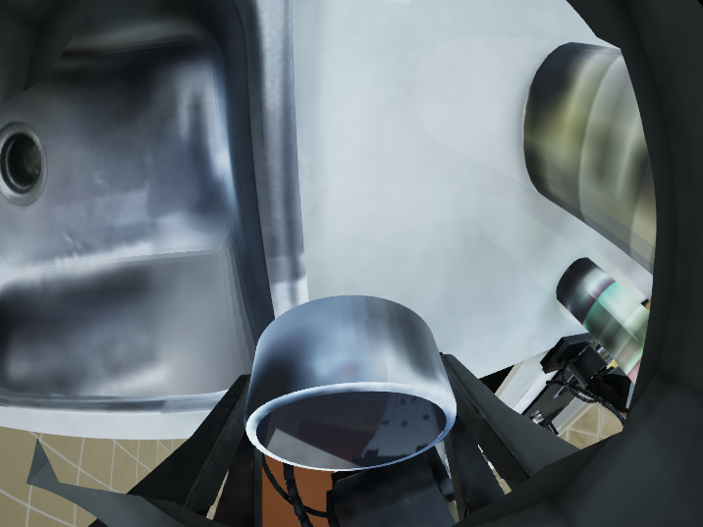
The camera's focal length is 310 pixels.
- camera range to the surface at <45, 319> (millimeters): 230
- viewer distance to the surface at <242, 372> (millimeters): 245
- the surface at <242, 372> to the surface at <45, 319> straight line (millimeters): 270
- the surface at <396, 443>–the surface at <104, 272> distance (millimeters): 397
